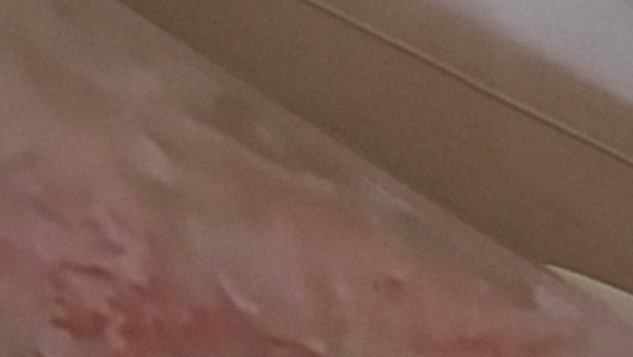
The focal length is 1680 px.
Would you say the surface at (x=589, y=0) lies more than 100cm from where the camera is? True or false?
false
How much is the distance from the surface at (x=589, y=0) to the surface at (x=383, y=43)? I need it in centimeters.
8.2cm
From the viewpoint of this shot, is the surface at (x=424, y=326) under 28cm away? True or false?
false
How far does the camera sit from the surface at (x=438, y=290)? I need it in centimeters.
65.2cm
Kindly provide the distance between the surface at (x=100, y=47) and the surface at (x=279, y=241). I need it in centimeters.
10.0cm
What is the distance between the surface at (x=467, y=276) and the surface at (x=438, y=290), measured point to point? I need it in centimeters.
2.4cm
